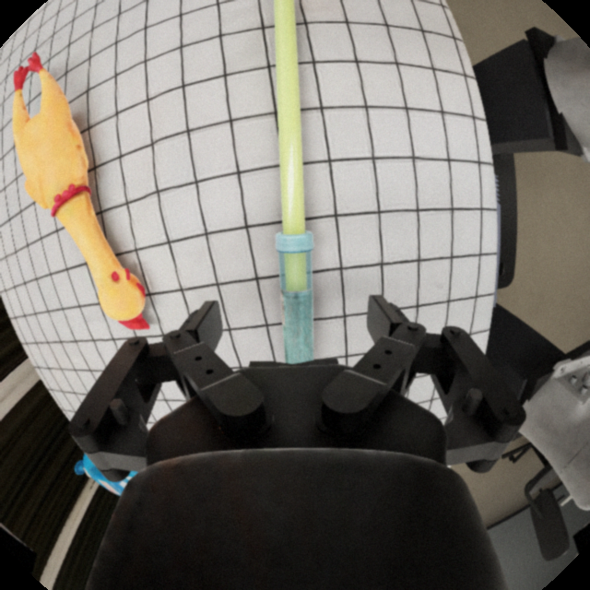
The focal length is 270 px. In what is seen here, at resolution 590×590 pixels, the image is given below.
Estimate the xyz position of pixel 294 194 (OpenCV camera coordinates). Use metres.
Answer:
(0.000, -0.075, 0.188)

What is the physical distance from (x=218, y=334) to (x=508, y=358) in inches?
19.24

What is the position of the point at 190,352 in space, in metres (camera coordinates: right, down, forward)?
(-0.036, 0.020, 0.084)

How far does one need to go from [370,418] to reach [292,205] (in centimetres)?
16.4

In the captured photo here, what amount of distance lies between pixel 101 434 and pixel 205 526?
2.45 inches

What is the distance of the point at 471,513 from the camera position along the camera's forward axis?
2.2 centimetres

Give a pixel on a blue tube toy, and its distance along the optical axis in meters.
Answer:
[300, 313], 0.218 meters

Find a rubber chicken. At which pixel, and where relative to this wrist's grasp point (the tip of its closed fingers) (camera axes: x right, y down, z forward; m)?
(53, 158), offset (-0.207, -0.126, -0.017)

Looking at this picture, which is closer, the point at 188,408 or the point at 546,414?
the point at 188,408

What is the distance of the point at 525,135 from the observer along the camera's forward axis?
212 mm

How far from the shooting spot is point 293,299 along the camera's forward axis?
0.213m

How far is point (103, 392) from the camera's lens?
6.8 cm

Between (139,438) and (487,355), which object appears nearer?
(139,438)

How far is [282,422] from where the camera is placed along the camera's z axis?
6.3 cm

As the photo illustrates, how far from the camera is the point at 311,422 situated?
6.3cm

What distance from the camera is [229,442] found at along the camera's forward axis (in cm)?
5.7

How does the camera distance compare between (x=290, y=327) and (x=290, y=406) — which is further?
(x=290, y=327)

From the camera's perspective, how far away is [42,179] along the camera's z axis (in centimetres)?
14.0

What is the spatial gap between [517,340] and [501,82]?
0.458 metres
